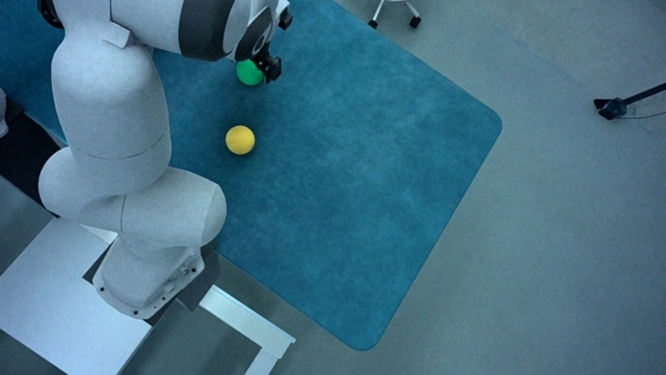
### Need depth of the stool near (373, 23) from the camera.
That's 212 cm.

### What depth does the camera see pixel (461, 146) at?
Roughly 123 cm.

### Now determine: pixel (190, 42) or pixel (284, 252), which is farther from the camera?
Pixel (284, 252) is further away.

